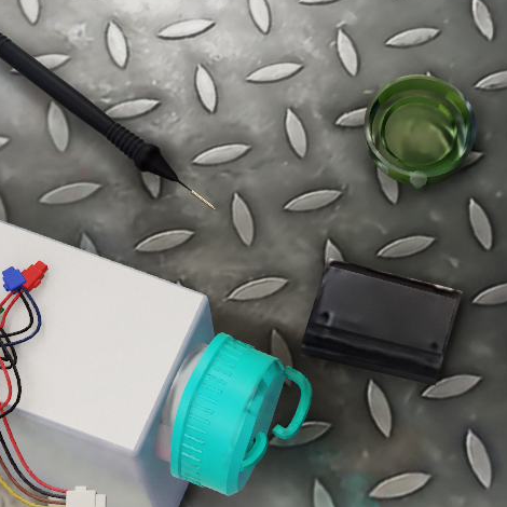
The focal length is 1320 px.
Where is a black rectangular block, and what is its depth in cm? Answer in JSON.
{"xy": [373, 323], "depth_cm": 54.8}
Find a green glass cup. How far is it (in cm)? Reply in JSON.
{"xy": [409, 134], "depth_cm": 59.1}
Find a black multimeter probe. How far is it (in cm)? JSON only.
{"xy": [39, 71], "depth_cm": 57.7}
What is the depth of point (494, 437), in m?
0.549
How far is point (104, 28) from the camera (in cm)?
60.0
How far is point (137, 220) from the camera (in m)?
0.568
